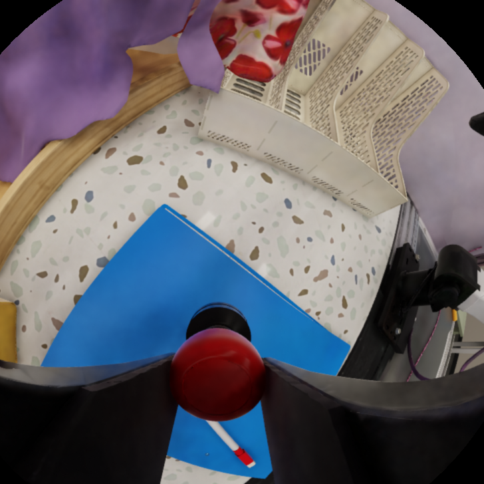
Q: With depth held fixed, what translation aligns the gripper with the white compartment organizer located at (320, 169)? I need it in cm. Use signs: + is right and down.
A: (13.2, -8.2)
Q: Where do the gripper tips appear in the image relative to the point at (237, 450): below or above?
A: above
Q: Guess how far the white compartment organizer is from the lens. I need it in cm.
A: 25.4
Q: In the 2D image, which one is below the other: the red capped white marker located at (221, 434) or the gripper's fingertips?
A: the red capped white marker located at (221, 434)
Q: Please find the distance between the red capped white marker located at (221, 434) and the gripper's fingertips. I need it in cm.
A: 17.3
